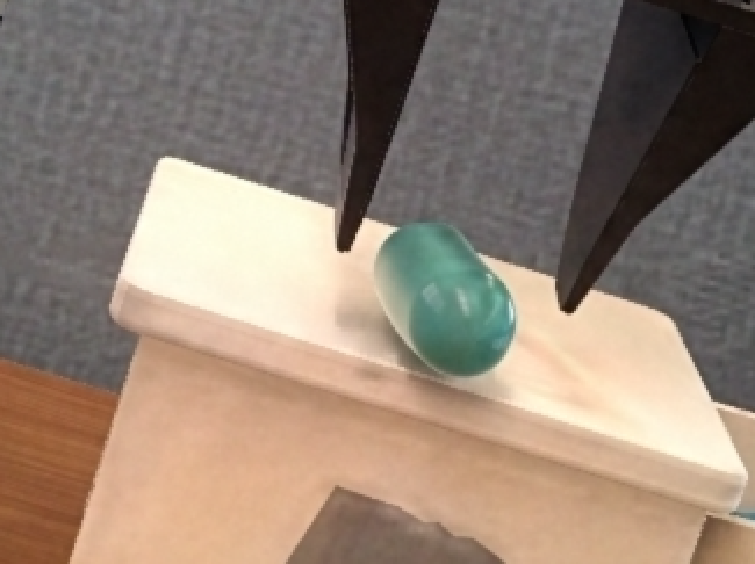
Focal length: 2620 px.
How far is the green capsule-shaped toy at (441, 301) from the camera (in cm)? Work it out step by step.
Physical size: about 2.4 cm
Edges: (402, 336), (485, 264)
Size in the image = sqrt((485 - 402)^2 + (336 - 264)^2) = 110 px
Distance = focal length * physical size / size in the image = 2620 * 2.4 / 110 = 57.2 cm
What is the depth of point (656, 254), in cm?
85.2
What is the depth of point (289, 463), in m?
0.587
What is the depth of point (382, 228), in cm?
71.2
